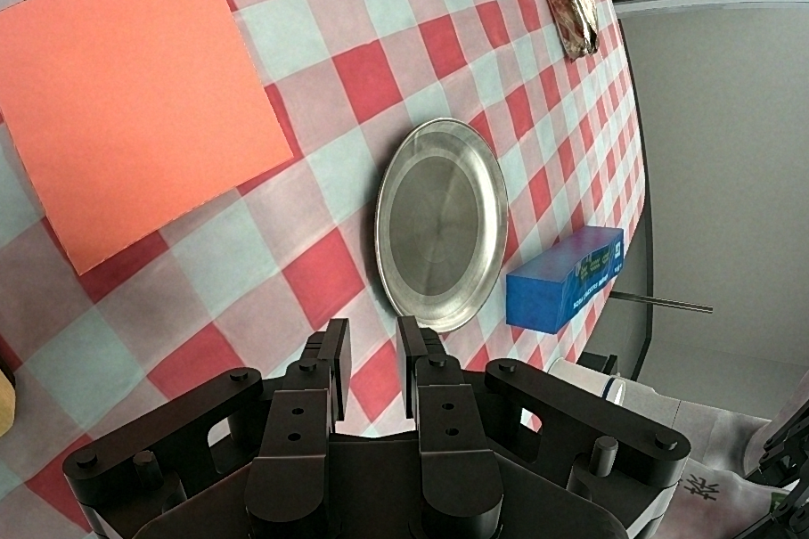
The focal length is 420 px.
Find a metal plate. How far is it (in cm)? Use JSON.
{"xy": [443, 216], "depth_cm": 27.8}
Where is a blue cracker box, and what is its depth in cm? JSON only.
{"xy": [529, 297], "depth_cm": 33.1}
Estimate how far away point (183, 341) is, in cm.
17.1
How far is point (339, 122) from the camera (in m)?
0.21
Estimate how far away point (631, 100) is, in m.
0.62
